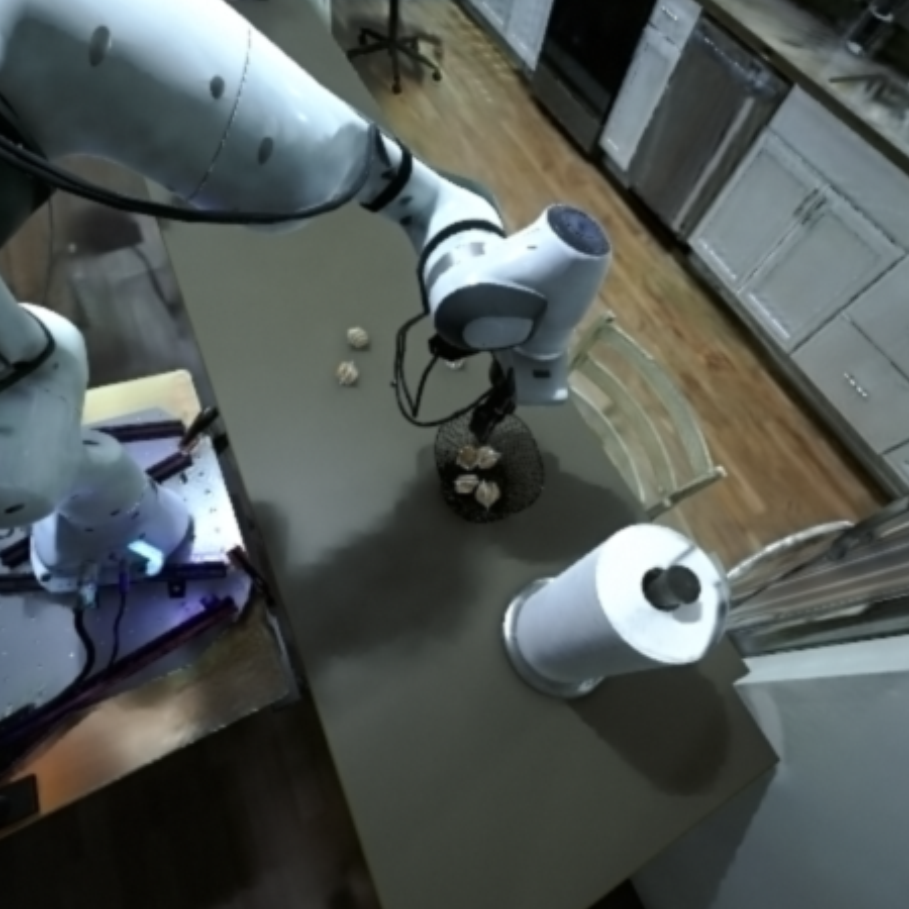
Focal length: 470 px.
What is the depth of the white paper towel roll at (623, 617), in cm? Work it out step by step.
True size ≈ 14.3 cm
Endpoints: (610, 537), (633, 672)
Apparent size = √((633 - 610)² + (672 - 537)²) = 137 px
Distance = focal length · true size / apparent size = 470 · 14.3 / 137 = 49.1 cm
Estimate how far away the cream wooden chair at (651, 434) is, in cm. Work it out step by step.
True size ≈ 43.5 cm
Endpoints: (584, 333), (692, 496)
Apparent size = √((692 - 584)² + (496 - 333)²) = 196 px
Distance = focal length · true size / apparent size = 470 · 43.5 / 196 = 104.3 cm
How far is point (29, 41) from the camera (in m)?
0.23
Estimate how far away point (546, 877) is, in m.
0.61
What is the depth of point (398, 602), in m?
0.73
